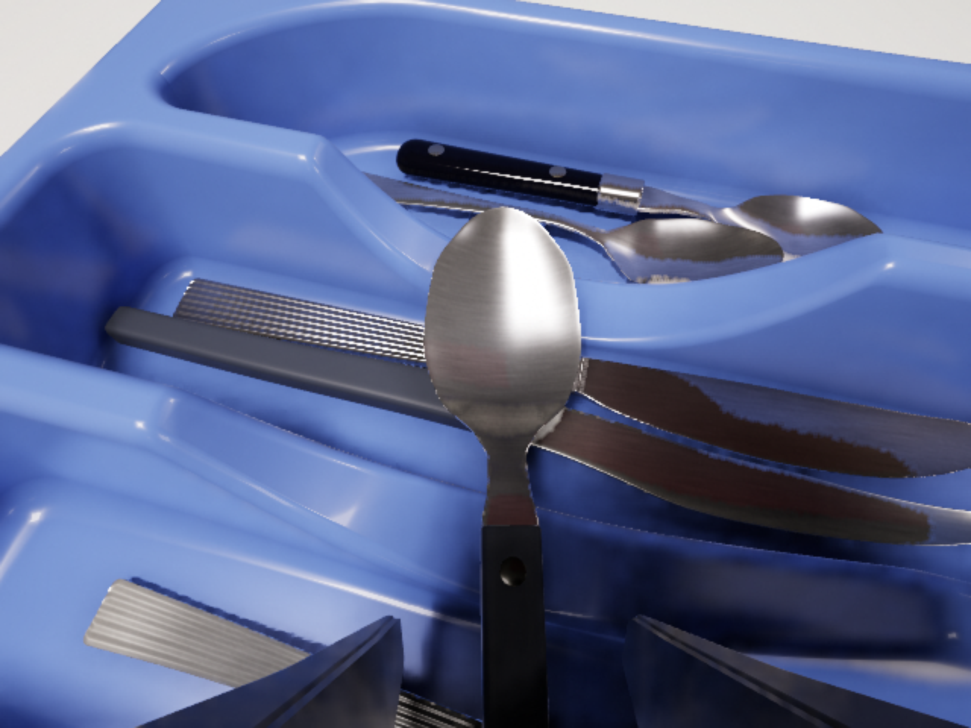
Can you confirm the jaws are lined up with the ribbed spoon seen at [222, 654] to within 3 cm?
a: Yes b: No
b
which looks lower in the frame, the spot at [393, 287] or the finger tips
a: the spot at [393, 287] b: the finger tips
b
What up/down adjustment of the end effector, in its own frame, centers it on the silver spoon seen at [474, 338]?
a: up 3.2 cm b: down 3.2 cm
a
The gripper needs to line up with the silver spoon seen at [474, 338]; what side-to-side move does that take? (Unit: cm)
Left 0.8 cm
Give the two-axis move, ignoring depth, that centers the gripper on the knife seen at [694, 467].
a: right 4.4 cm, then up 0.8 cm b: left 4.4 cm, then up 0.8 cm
a
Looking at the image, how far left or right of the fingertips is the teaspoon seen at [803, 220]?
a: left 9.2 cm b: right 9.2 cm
b
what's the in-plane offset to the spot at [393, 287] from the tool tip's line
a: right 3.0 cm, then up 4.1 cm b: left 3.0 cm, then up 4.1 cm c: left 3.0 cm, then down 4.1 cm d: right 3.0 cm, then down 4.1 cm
b
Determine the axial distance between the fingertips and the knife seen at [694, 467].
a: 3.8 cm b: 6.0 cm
a
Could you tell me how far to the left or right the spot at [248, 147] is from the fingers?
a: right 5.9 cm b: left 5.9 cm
b
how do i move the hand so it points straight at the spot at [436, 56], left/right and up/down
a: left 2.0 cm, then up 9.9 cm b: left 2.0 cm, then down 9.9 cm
a
